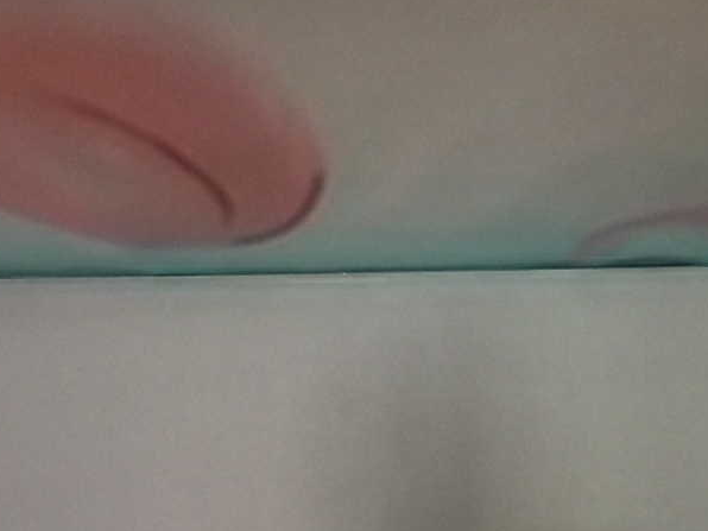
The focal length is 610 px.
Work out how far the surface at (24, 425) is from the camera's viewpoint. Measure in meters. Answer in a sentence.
From the lens, the surface at (24, 425) is about 0.195 metres away.
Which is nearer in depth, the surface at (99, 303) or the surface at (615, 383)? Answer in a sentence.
The nearer to the camera, of the surface at (99, 303) and the surface at (615, 383), is the surface at (615, 383).
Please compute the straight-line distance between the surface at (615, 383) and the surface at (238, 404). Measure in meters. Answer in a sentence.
The surface at (238, 404) lies at a distance from the surface at (615, 383) of about 0.115 metres.
